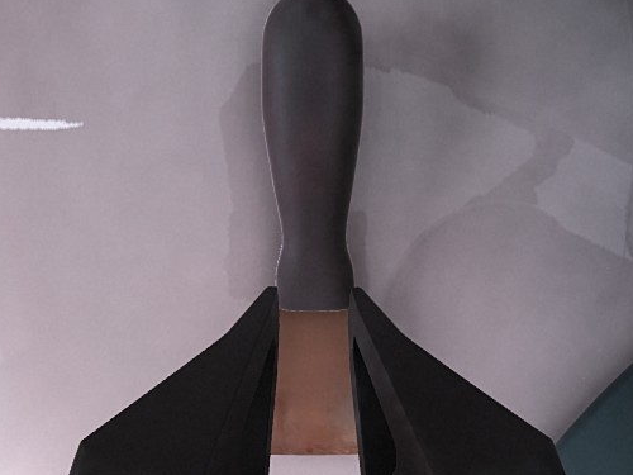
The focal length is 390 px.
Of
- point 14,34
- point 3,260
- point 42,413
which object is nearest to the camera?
point 14,34

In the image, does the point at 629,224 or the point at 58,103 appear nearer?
the point at 58,103

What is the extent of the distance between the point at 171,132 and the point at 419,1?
0.363 ft

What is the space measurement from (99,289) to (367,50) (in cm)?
14.9

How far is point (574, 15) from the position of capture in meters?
0.13

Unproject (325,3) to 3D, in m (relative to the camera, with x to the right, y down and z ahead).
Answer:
(0.002, -0.068, 0.098)

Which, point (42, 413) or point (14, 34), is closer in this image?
point (14, 34)

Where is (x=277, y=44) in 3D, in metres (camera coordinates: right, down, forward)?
(-0.012, -0.056, 0.102)

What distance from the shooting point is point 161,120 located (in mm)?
137

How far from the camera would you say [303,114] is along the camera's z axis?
0.11 meters

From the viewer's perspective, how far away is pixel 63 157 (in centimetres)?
13.7

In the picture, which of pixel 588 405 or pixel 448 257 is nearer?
pixel 448 257

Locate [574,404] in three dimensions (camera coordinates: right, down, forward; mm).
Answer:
(156, 103, 183)

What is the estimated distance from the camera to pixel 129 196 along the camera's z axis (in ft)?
0.47

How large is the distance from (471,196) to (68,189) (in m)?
0.17

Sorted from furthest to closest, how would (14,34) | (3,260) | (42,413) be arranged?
(42,413) → (3,260) → (14,34)

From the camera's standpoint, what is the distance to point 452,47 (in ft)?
0.44

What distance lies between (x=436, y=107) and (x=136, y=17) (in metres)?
0.13

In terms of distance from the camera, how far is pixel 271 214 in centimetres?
14.7

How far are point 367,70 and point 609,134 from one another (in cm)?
12.5

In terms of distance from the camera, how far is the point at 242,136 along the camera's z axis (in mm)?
140

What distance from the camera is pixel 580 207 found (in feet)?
0.50

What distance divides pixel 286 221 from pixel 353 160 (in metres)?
0.03
